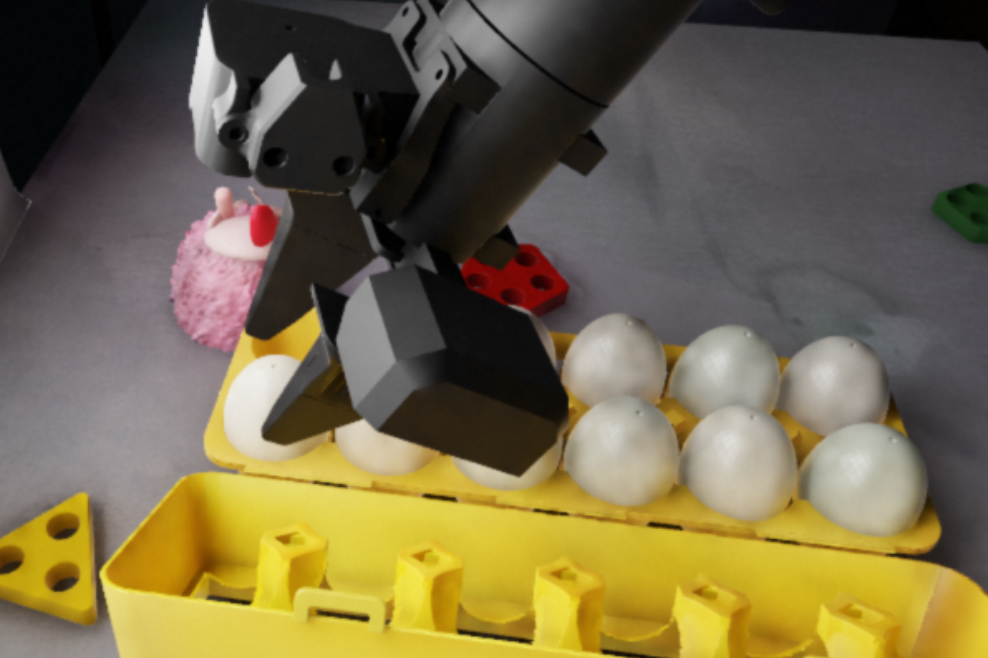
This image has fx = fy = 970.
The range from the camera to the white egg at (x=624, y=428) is 33.8cm.
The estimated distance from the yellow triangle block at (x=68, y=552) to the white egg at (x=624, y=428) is 20.2cm.
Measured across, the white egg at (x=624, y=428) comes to 3.9cm.
